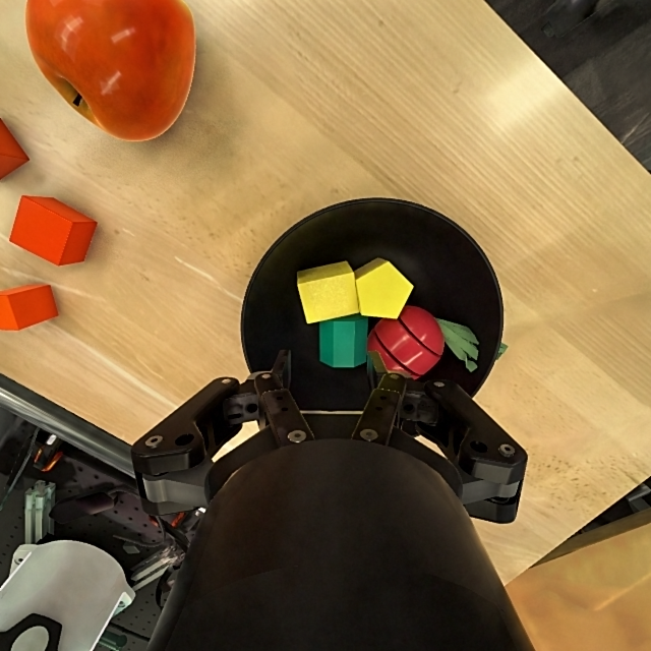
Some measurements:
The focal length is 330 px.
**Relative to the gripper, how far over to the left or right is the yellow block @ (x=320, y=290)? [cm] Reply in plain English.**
Roughly 0.6 centimeters left.

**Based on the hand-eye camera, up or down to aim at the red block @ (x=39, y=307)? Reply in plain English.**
Go up.

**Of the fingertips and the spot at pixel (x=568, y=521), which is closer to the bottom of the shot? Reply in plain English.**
The spot at pixel (x=568, y=521) is nearer the bottom of the shot than the fingertips.

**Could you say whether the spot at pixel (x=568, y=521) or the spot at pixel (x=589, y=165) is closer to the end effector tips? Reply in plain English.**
the spot at pixel (x=589, y=165)

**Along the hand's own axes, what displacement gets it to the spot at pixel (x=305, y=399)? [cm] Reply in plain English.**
It's 1.8 centimeters left, 4.6 centimeters down and 3.1 centimeters forward.

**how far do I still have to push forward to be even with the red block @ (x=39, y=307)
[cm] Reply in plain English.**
Roughly 5.7 centimeters ahead of the tips.

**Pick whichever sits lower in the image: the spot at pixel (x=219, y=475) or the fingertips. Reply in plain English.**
In the image, the spot at pixel (x=219, y=475) appears lower than the fingertips.

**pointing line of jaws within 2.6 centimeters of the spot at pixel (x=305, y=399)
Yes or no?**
No.

